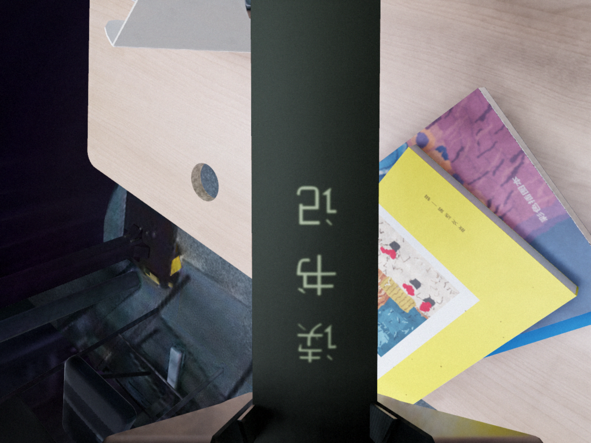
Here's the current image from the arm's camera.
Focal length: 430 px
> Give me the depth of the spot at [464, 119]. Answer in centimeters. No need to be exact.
29
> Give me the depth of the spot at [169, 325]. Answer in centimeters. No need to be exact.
194
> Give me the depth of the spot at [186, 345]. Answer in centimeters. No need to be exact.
190
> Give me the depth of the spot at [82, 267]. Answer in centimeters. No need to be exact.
166
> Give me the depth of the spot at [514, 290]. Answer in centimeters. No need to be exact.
29
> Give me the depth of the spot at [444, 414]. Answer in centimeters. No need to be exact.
10
